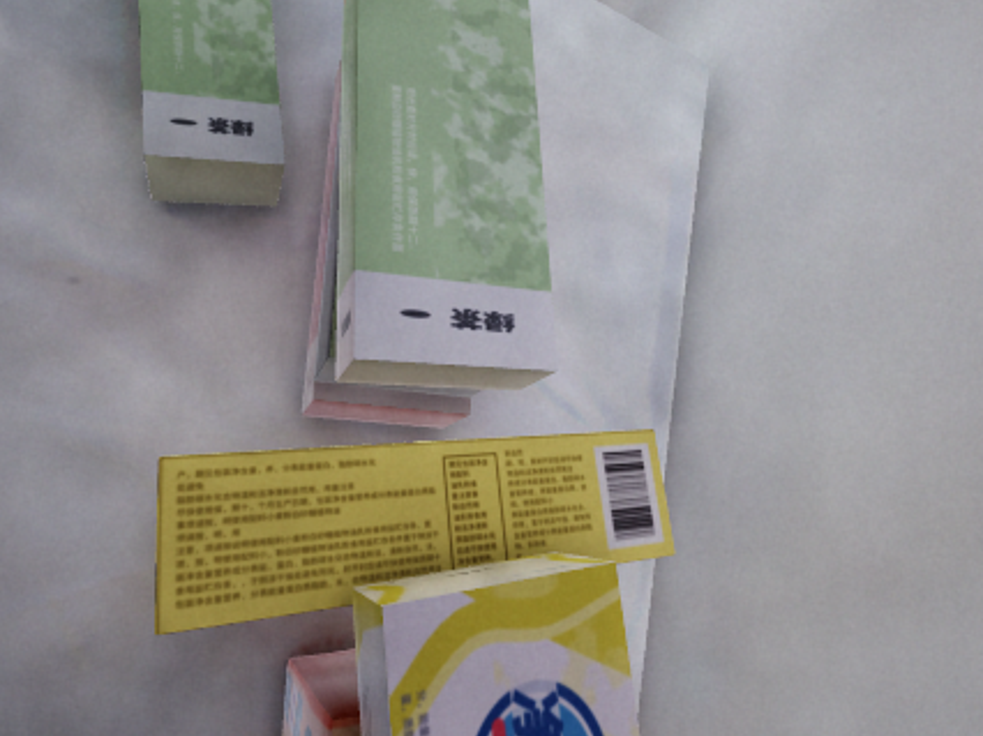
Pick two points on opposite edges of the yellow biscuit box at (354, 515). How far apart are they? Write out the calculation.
Actual size: about 15.1 cm
Edges: (156, 546), (659, 468)
Apparent size = sqrt((659 - 156)^2 + (546 - 468)^2) = 509 px
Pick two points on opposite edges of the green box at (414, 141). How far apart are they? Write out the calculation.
Actual size: about 7.5 cm
Edges: (339, 140), (539, 144)
Apparent size = sqrt((539 - 339)^2 + (144 - 140)^2) = 200 px
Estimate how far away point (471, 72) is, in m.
0.24
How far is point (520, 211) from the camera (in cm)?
23.3
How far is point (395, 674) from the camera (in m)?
0.14
